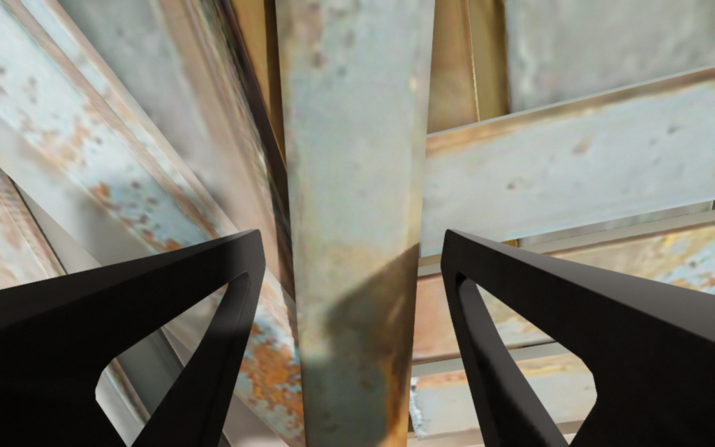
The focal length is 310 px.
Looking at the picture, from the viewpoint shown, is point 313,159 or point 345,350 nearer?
point 313,159

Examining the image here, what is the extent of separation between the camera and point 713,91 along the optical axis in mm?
90

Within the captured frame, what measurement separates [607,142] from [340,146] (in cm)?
8.4

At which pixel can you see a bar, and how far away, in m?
[77,41], 0.092 m

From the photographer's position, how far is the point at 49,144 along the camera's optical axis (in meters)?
0.096

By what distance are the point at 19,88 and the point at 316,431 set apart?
0.508ft

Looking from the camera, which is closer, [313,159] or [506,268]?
[506,268]

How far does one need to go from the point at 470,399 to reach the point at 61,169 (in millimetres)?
181

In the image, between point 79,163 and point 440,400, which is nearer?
point 79,163

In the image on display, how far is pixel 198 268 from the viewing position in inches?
2.37

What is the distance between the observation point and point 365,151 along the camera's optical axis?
9.3cm

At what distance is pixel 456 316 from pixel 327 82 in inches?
2.95

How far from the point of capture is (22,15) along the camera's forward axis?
0.281 feet

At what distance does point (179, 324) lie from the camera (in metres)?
0.121

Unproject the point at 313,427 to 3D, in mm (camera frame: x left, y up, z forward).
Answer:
(18, -84, 126)

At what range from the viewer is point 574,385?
13.4 cm

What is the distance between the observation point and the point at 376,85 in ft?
0.286

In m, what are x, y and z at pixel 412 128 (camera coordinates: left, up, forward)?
(-0.016, 0.028, 0.090)
